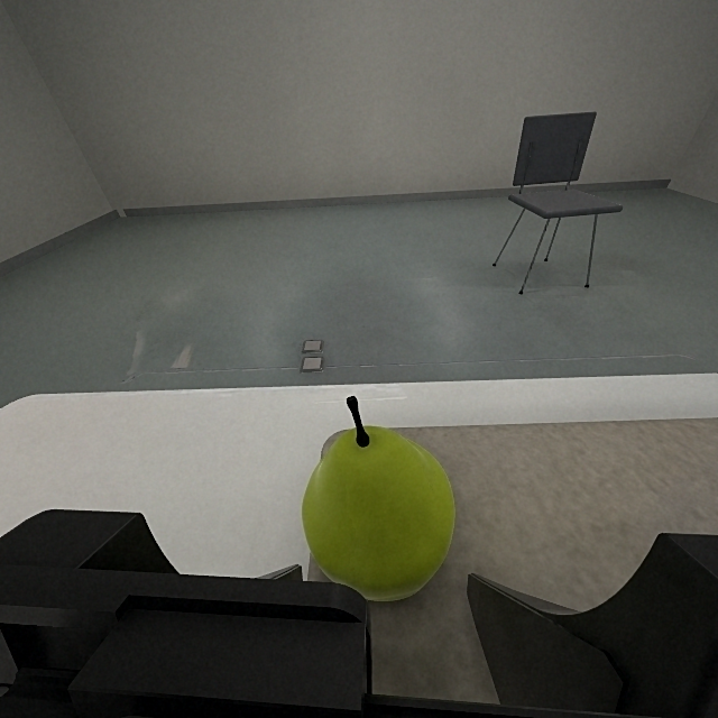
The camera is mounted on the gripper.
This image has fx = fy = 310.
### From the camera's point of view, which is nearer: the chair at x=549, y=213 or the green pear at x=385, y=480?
The green pear.

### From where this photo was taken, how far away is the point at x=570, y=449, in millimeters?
About 196 millimeters.

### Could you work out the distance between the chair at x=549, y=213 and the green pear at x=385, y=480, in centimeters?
About 198.0 centimeters.

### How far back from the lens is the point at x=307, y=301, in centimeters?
About 198.7 centimeters.

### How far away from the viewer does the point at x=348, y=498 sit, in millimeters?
About 114 millimeters.

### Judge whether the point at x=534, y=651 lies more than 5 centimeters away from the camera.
Yes.

